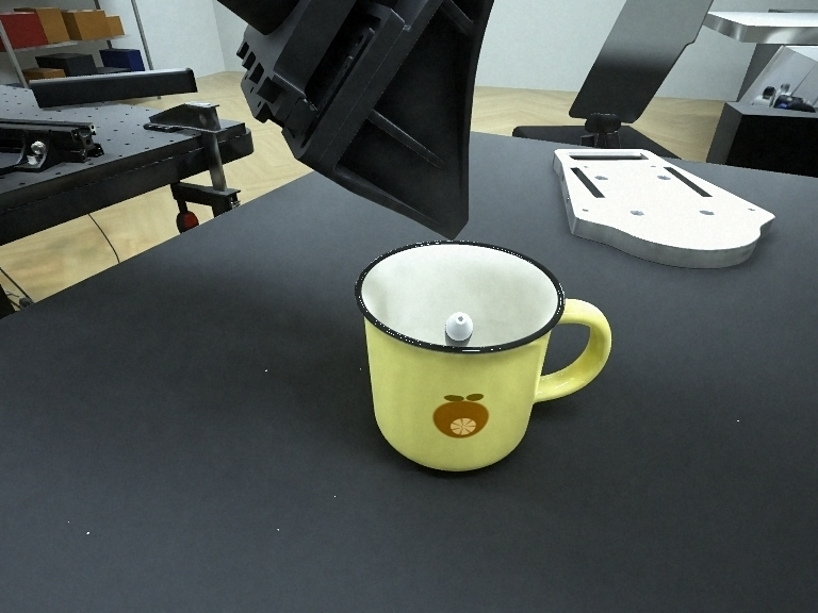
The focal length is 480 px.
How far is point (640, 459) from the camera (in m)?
0.251
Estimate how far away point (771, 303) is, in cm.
37.0
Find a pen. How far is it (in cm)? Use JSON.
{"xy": [461, 329], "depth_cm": 16.9}
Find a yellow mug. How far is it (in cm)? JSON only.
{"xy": [407, 324], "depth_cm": 27.8}
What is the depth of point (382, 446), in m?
0.257
